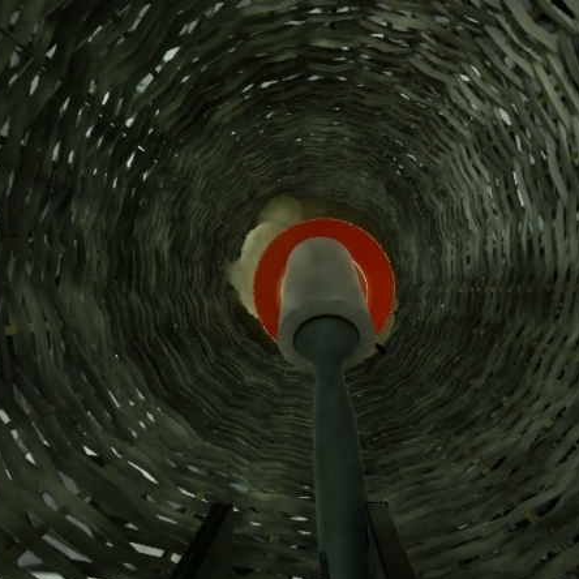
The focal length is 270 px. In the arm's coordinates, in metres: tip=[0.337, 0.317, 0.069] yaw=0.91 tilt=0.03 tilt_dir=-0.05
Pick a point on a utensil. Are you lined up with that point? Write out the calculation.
Utensil: at (325, 274)
Going straight down, the gripper lands at: (305, 431)
Error right in the image ~ 0.012 m
Error up in the image ~ 0.100 m
Image right, in the arm's axes = (cos(yaw), sin(yaw)) = (cos(0.91), sin(0.91)) = (0.614, 0.790)
Image up, in the arm's axes = (-sin(yaw), cos(yaw)) = (-0.790, 0.614)
Move = error right * image right + error up * image up = 0.012 * (0.614, 0.790) + 0.100 * (-0.790, 0.614) = (-0.072, 0.071) m
New position = tip + move = (0.337, 0.317) + (-0.072, 0.071) = (0.265, 0.388) m
Length of the move = sqrt((-0.072)**2 + 0.071**2) = 0.101 m
Lined up (within 0.02 m)? 0.101 >= 0.02, so no
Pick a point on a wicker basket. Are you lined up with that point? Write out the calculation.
Wicker basket: at (207, 334)
Going straight down, the gripper lands at: (305, 431)
Error right in the image ~ -0.078 m
Error up in the image ~ 0.062 m
Image right, in the arm's axes = (cos(yaw), sin(yaw)) = (cos(0.91), sin(0.91)) = (0.614, 0.790)
Image up, in the arm's axes = (-sin(yaw), cos(yaw)) = (-0.790, 0.614)
Move = error right * image right + error up * image up = -0.078 * (0.614, 0.790) + 0.062 * (-0.790, 0.614) = (-0.097, -0.024) m
New position = tip + move = (0.337, 0.317) + (-0.097, -0.024) = (0.240, 0.293) m
Length of the move = sqrt((-0.097)**2 + (-0.024)**2) = 0.100 m
Lined up (within 0.02 m)? 0.100 >= 0.02, so no
